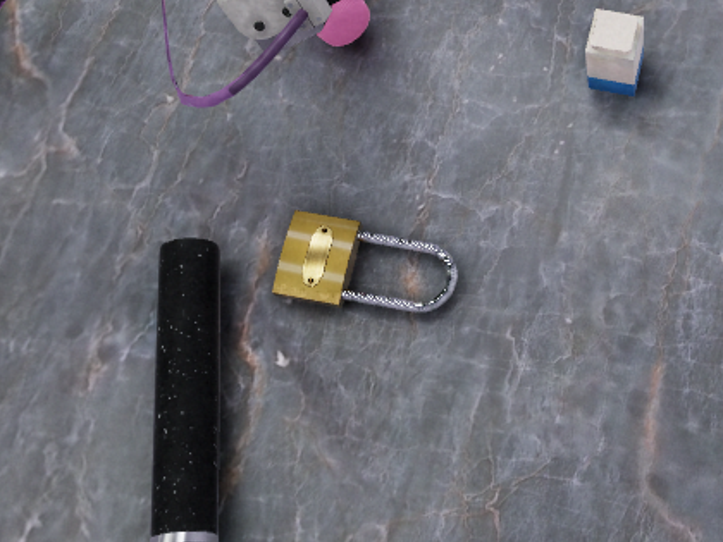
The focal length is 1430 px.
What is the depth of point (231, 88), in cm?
76.5
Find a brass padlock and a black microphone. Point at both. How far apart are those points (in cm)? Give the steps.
Brass padlock: at (314, 276), depth ≈ 91.2 cm
Black microphone: at (190, 386), depth ≈ 86.5 cm
Offset in the image plane ≈ 9.2 cm
Depth offset = 91.2 - 86.5 = 4.7 cm
Distance = √(offset in the image plane² + depth offset²) = √(9.2² + 4.7²) = 10.3 cm
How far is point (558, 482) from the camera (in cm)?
86.8
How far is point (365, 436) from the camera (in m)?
0.887
